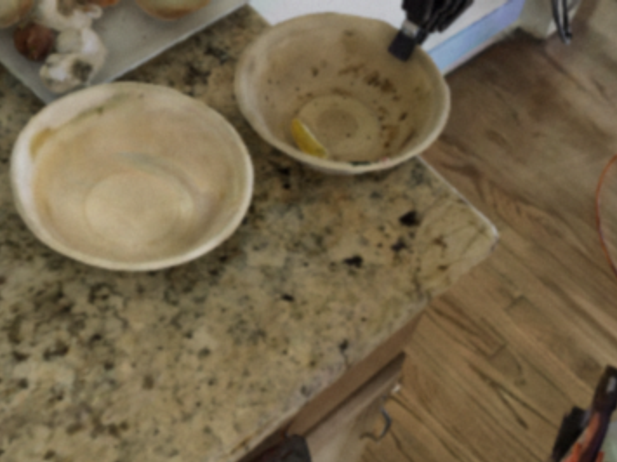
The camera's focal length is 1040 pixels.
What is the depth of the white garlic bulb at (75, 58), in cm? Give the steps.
Actual size ≈ 7.0 cm
Edges: (56, 93), (93, 29)
Size in pixels = sqrt((93 - 56)^2 + (93 - 29)^2) = 74 px
Depth = focal length * actual size / size in pixels = 1040 * 7.0 / 74 = 98.4 cm
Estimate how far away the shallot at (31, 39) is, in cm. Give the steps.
Actual size ≈ 3.7 cm
Edges: (14, 31), (50, 49)
Size in pixels = sqrt((50 - 14)^2 + (49 - 31)^2) = 40 px
Depth = focal length * actual size / size in pixels = 1040 * 3.7 / 40 = 96.2 cm
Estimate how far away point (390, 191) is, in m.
1.042
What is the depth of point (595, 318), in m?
2.158
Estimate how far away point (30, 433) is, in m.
0.821
